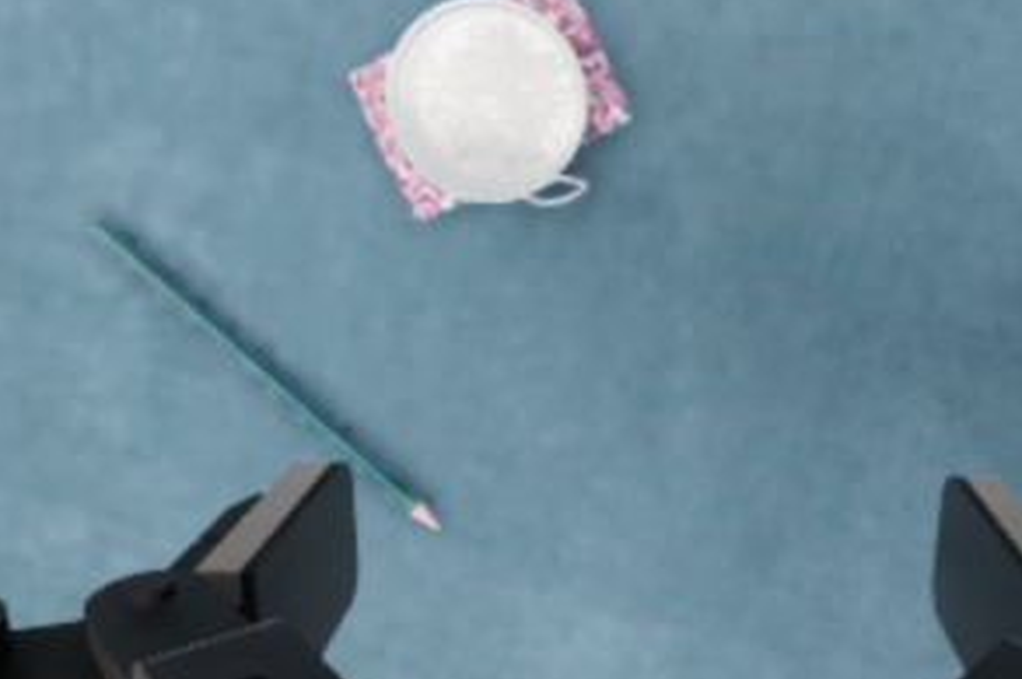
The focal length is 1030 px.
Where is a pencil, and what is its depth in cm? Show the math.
Pixel: (334, 432)
Edges: (94, 224), (442, 531)
Size in the image = sqrt((442 - 94)^2 + (531 - 224)^2) = 464 px
Real size ≈ 17.0 cm
Distance = focal length * real size / size in the image = 1030 * 17.0 / 464 = 37.7 cm
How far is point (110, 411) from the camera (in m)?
0.40
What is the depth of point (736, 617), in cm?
42.2
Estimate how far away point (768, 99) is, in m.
0.36
